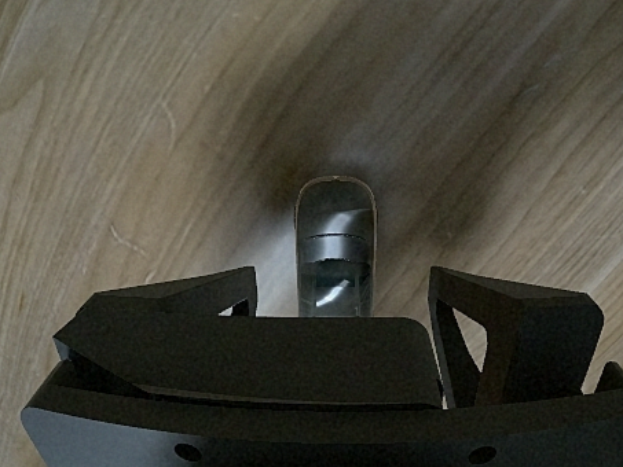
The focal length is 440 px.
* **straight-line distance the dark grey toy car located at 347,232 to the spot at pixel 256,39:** 7.9cm.
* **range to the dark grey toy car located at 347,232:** 15.7cm.
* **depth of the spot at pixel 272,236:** 17.7cm.
